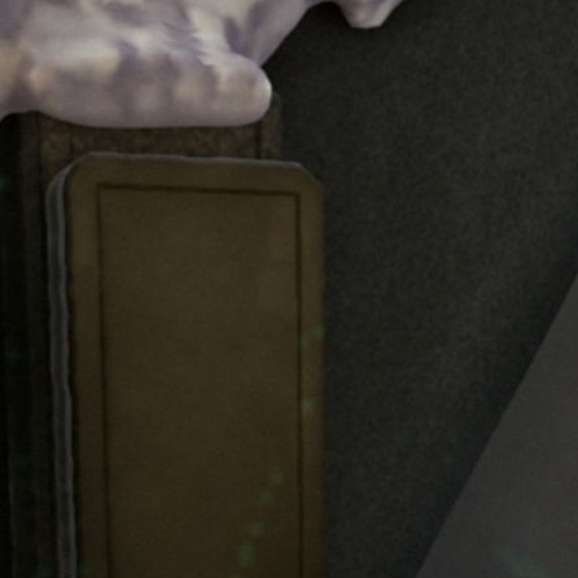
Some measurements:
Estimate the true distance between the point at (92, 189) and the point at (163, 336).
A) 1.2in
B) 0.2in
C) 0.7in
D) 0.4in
A) 1.2in
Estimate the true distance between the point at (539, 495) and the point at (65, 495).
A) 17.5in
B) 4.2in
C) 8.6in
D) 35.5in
A) 17.5in
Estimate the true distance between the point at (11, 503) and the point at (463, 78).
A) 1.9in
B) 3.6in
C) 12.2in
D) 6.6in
D) 6.6in
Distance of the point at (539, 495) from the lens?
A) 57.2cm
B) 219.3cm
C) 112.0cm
A) 57.2cm
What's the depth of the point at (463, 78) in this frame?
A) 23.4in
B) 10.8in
B) 10.8in
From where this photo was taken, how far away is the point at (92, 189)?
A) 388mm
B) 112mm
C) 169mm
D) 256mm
C) 169mm
